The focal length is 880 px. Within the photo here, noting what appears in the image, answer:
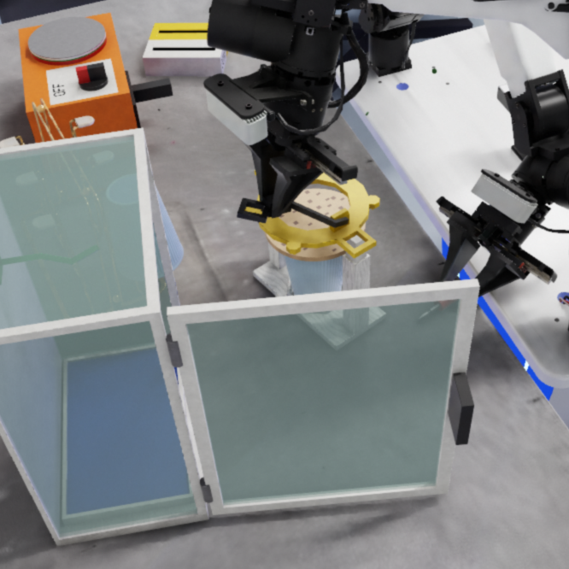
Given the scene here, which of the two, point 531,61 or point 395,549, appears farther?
point 531,61

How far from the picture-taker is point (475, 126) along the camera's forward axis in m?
1.26

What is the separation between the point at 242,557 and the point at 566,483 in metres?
0.33

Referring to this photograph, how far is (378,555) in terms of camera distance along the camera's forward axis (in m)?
0.83

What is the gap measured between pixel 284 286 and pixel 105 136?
1.123ft

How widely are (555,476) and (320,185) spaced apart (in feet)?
1.67

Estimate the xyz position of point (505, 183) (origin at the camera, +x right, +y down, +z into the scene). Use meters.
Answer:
(0.238, -0.109, 0.948)

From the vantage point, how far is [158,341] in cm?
66.1

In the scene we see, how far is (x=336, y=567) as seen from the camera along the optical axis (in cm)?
82.0

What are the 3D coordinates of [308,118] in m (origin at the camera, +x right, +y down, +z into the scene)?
(0.022, -0.147, 0.779)

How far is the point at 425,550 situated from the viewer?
827 mm

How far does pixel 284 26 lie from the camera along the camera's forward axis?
0.73 m

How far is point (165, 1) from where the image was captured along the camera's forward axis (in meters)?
1.57

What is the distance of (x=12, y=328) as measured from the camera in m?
0.64

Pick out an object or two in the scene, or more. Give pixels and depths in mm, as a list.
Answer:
- cabinet (313, 400): 729 mm
- ring (337, 231): 868 mm

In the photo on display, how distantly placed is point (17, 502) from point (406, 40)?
870mm

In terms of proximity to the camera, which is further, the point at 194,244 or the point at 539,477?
the point at 194,244

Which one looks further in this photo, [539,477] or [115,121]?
[115,121]
